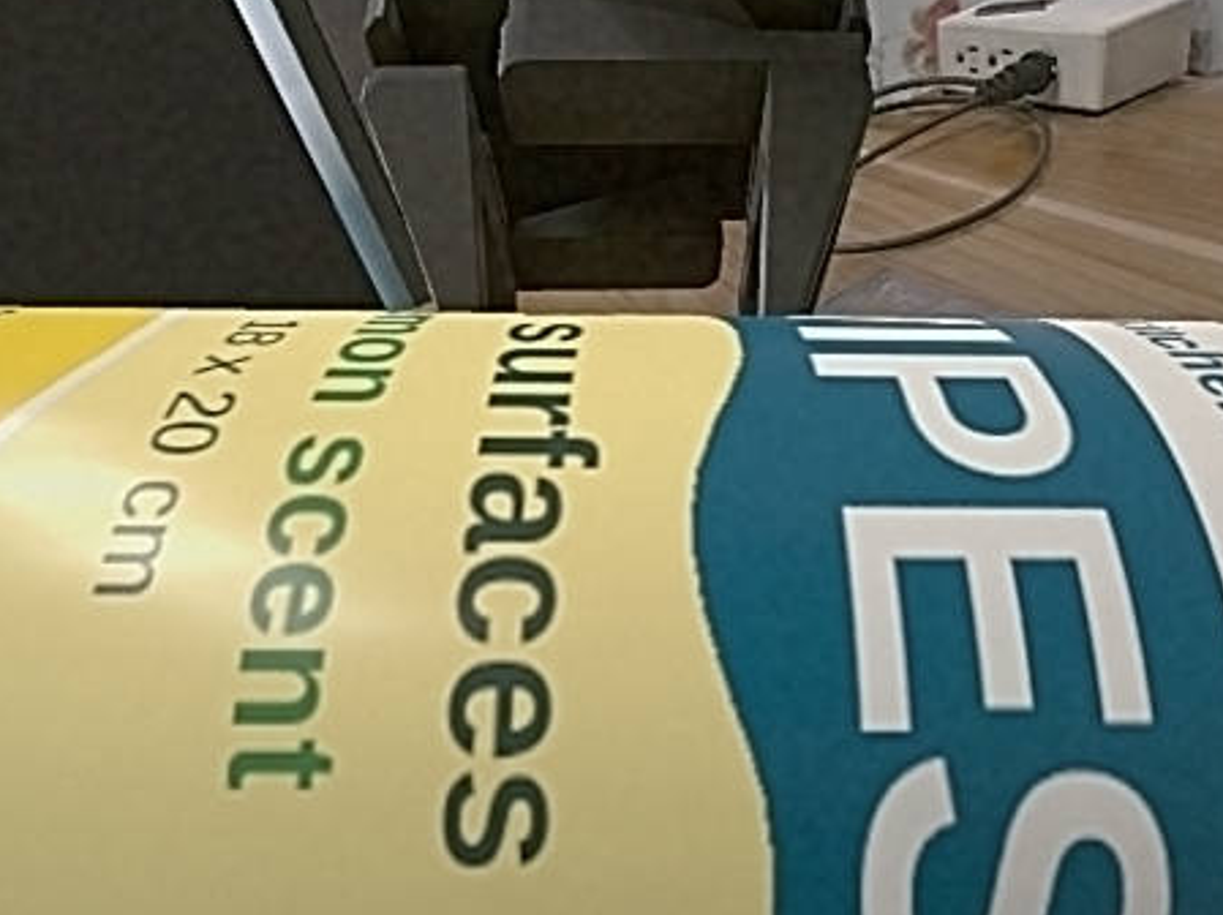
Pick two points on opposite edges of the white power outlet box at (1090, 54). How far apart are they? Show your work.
Actual size ≈ 15.1 cm
Edge pixels: (937, 54), (1187, 54)
Size in the image = 1187 - 937 = 250 px
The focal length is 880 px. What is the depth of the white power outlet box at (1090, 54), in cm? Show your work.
Distance = focal length * actual size / size in the image = 880 * 15.1 / 250 = 53.2 cm
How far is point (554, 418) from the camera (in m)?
0.081
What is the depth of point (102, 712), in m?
0.067
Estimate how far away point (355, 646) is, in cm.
6.9
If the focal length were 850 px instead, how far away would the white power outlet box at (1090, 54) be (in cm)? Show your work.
Distance = focal length * actual size / size in the image = 850 * 15.1 / 250 = 51.3 cm
